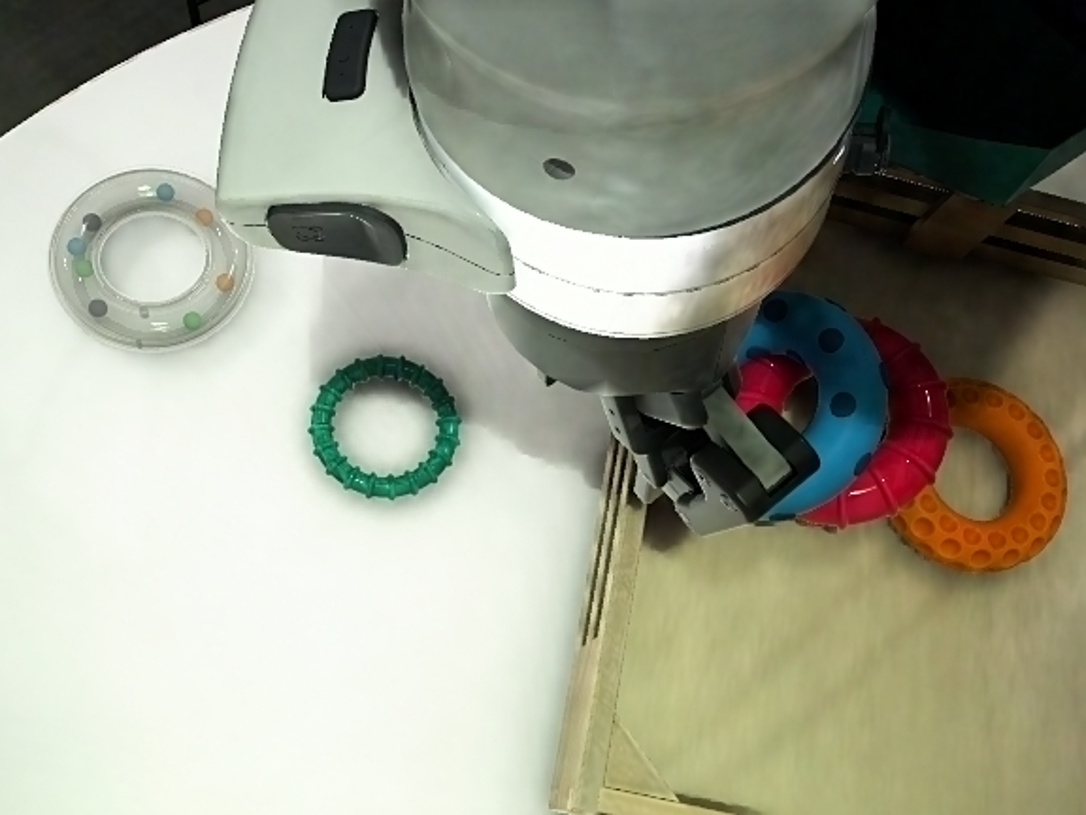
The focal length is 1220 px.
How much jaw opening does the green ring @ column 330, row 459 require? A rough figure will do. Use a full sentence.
From the image, the width of the green ring @ column 330, row 459 is estimated at 6 centimeters.

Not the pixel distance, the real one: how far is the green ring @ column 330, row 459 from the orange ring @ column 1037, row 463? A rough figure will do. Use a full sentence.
The straight-line distance between the green ring @ column 330, row 459 and the orange ring @ column 1037, row 463 is 31 centimeters.

